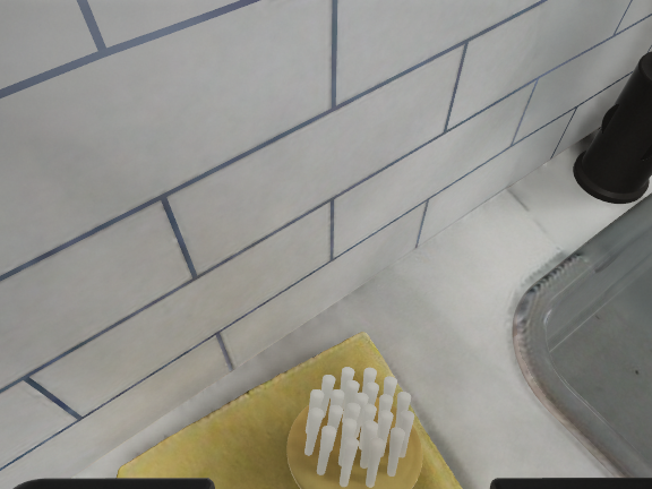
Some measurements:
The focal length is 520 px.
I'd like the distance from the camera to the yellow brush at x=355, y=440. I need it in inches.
Somewhere near 5.4 in.
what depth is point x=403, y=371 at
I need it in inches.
It's about 8.3 in away.
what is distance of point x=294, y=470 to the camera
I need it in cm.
It's about 14.7 cm away.
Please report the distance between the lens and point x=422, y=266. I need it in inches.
9.5 in from the camera.
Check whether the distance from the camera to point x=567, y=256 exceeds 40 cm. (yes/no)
no
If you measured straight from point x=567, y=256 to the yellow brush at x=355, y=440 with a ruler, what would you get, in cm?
Just about 15.7 cm.
